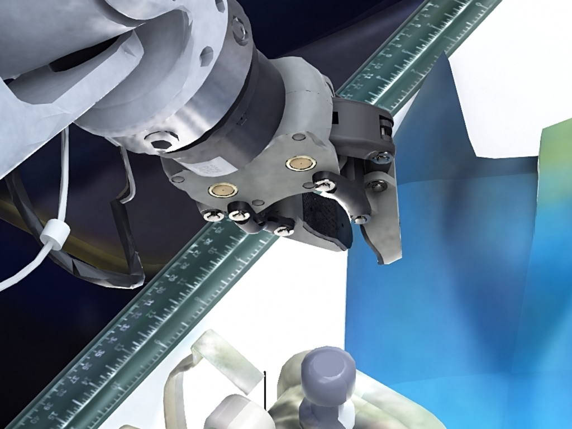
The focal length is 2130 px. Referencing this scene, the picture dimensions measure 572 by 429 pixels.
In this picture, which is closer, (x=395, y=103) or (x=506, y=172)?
(x=506, y=172)

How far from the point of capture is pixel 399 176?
3.485 feet

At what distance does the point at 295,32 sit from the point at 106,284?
0.546 metres

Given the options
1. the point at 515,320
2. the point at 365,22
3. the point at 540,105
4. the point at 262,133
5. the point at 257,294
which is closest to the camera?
the point at 262,133

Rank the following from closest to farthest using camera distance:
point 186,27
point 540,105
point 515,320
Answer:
point 186,27 → point 515,320 → point 540,105

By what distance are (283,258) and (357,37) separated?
1.050 feet

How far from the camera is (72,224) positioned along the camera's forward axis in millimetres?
1265

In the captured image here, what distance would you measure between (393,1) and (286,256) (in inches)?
13.75

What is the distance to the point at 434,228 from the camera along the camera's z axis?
1022 mm

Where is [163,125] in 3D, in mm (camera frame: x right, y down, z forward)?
(-48, -35, 828)

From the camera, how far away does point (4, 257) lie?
1.425 meters

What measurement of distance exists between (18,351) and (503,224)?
1.928 feet

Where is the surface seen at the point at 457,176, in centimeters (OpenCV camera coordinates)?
(8.4, -1.8, 103.9)

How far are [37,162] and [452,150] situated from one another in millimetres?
329

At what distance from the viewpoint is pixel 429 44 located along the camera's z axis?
119.0 cm

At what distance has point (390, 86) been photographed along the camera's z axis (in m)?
1.169

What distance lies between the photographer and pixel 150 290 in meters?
1.077

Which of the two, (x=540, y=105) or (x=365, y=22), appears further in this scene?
(x=365, y=22)

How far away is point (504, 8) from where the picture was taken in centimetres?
120.8

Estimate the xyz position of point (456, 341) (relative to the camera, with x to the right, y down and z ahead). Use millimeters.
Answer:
(78, 58, 977)

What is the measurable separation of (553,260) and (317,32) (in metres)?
0.427

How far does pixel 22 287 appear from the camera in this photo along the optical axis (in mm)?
1438

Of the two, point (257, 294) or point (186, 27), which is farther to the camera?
point (257, 294)
